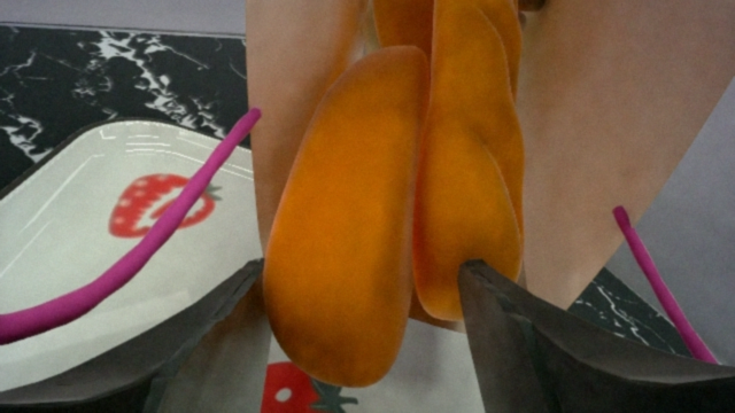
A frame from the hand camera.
- Give the depth of the smooth long bread loaf at (342, 319) relative to the camera. Measure in cm.
- 10.9 cm
- From the camera, how far is the surface at (397, 22)? Measure in cm.
- 27.4 cm
- How much distance separates the camera from the surface at (634, 137)? Measure in cm.
- 16.4 cm
- distance camera the surface at (260, 102)
Measure in cm.
- 14.9 cm
- Depth to the surface at (203, 383), please. Measure in cm.
- 8.9 cm
- When you look at this picture and think about how far things are from the camera, which would you say is nearer, the surface at (195, 67) or the surface at (666, 48)?
- the surface at (666, 48)
